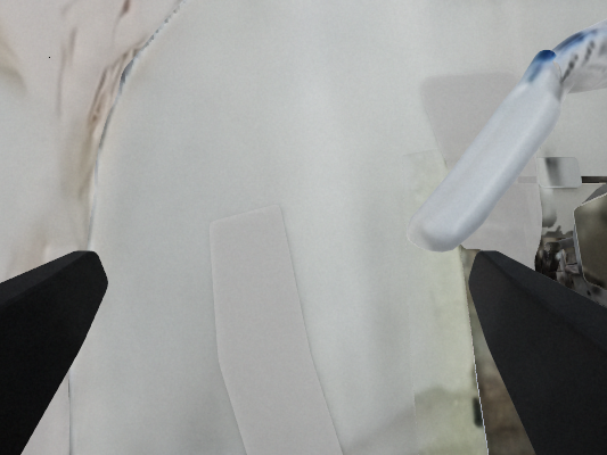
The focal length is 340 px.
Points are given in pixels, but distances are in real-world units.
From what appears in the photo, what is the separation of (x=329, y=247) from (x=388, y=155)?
10.3 centimetres

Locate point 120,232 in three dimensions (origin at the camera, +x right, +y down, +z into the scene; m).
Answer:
(-0.160, 0.004, 0.306)

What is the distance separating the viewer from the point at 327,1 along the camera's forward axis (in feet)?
1.156

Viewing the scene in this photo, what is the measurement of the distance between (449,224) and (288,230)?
0.175 metres

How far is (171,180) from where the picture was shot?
1.034 feet

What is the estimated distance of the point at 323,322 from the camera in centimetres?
28.3

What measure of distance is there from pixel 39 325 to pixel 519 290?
8.7cm

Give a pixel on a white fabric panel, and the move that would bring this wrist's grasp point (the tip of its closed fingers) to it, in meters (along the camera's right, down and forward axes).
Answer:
[267, 287], offset (-0.026, 0.040, 0.207)

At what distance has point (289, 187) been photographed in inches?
12.19

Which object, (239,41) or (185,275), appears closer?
(185,275)

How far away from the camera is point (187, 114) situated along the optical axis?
32.9cm

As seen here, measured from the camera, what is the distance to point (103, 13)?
33.6 centimetres

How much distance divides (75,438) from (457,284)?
0.327 meters

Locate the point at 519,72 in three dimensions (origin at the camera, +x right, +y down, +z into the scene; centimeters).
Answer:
(21.3, -15.3, 32.7)

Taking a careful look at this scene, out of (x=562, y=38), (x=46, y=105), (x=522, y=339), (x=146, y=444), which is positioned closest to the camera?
(x=522, y=339)

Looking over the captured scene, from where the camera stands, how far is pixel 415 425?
10.37 inches

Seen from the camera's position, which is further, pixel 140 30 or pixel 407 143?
pixel 140 30

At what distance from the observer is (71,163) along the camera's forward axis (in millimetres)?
305
